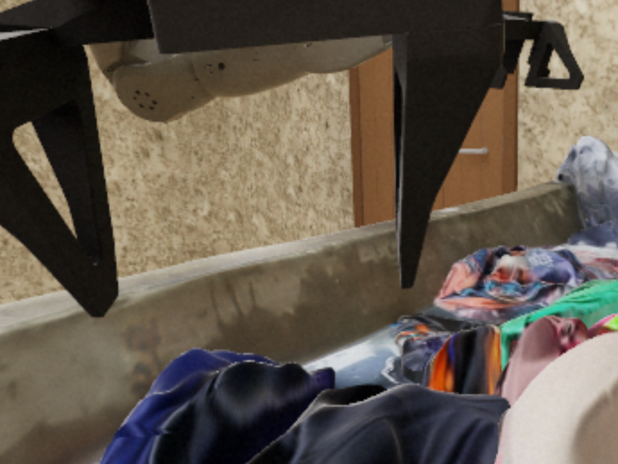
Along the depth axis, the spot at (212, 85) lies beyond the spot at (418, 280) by thirteen inches.
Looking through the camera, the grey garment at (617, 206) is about twenty-eight inches away.
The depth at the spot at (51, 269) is seven inches.
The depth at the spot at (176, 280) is fifteen inches.
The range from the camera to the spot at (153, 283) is fifteen inches.
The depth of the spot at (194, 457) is ten inches.
